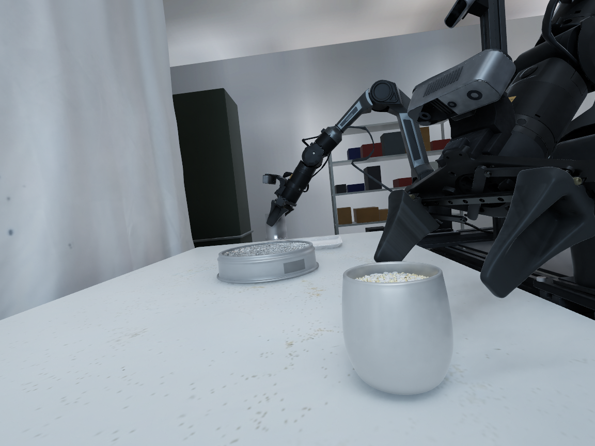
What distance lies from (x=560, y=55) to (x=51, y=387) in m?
0.51

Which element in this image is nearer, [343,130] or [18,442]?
[18,442]

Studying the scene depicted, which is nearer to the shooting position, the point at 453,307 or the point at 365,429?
the point at 365,429

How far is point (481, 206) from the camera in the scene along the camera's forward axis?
0.28 meters

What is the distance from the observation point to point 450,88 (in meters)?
0.22

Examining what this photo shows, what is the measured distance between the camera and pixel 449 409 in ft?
0.65

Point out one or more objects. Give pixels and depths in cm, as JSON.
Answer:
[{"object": "light grey cup", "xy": [416, 340], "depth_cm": 19.7}, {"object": "metal beaker", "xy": [276, 231], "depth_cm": 95.4}, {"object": "silver metal sieve", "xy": [265, 268], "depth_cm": 56.2}]

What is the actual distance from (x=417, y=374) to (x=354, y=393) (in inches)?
1.86

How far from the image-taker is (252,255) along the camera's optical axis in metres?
0.57

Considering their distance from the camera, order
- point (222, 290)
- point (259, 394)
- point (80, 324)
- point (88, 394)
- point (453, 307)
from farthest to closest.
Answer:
point (222, 290)
point (80, 324)
point (453, 307)
point (88, 394)
point (259, 394)

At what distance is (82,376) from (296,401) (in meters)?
0.20

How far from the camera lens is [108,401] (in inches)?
9.35

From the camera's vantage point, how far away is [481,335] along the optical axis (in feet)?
0.95

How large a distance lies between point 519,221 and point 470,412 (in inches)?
4.59

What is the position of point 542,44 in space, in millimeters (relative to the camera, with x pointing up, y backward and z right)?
(160, -294, 219)

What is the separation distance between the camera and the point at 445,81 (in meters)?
0.23

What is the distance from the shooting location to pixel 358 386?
0.23 metres

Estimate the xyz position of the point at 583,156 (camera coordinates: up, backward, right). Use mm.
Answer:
(64, -316, 274)
